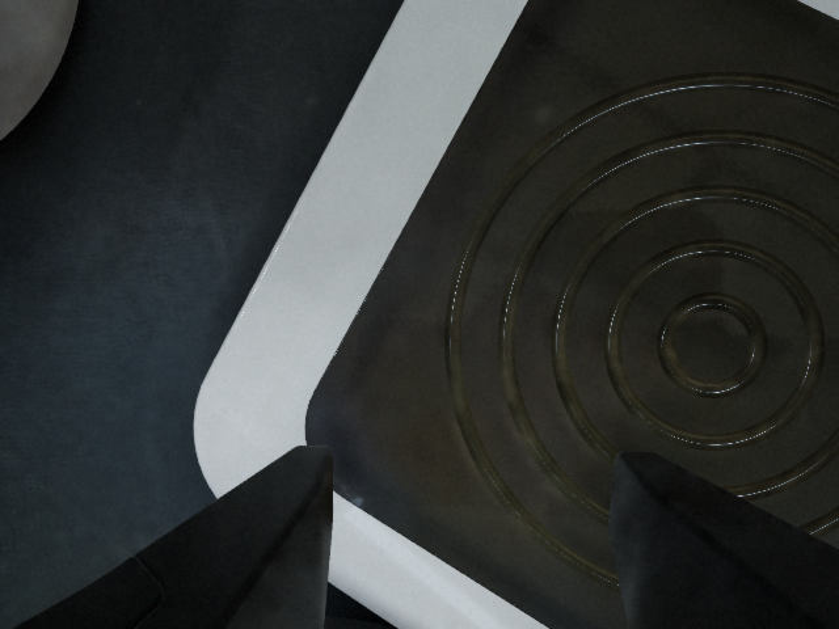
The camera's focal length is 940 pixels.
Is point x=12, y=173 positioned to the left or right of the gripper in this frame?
Confirmed: left.
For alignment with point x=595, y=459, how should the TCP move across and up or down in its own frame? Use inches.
To center point x=595, y=459 on the tool axis, the gripper moves 1.0 inches to the right and 0.9 inches down.
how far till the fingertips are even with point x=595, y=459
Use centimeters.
5.1 centimeters more.
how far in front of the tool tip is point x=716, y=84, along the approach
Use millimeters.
Roughly 65 millimeters ahead of the tips.
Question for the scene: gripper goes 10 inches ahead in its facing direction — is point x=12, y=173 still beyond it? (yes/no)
No.
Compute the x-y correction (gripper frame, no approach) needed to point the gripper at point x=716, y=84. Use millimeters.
The gripper should go 45 millimeters to the right and 41 millimeters up.
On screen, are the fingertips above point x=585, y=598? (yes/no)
Yes.
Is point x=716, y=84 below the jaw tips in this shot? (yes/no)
No.
